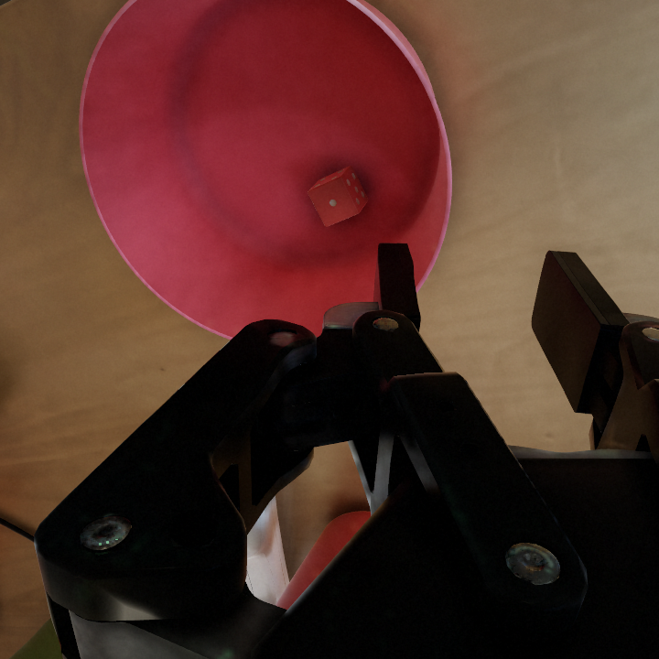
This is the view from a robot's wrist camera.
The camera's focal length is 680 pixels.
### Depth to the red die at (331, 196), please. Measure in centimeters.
Its depth is about 23.3 centimeters.

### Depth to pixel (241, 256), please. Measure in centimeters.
Its depth is about 26.1 centimeters.

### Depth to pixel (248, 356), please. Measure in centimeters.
Its depth is about 11.0 centimeters.

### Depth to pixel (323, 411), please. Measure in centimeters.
Its depth is about 12.0 centimeters.

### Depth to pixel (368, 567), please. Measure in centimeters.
Its depth is about 7.8 centimeters.

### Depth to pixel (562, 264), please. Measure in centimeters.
Its depth is about 15.3 centimeters.

